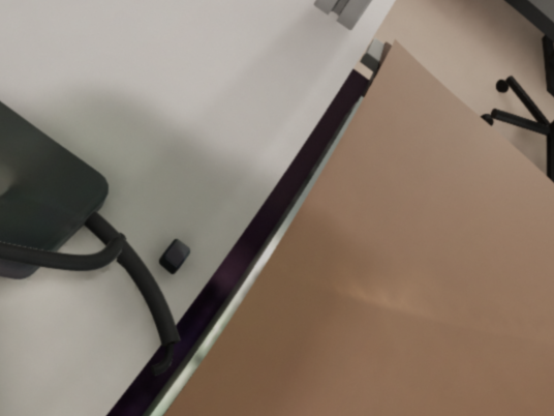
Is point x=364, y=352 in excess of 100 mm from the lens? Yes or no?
Yes
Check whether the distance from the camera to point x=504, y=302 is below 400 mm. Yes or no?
Yes
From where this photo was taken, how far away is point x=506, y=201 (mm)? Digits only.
391
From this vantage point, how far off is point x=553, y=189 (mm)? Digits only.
438
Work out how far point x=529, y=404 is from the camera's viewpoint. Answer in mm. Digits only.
298
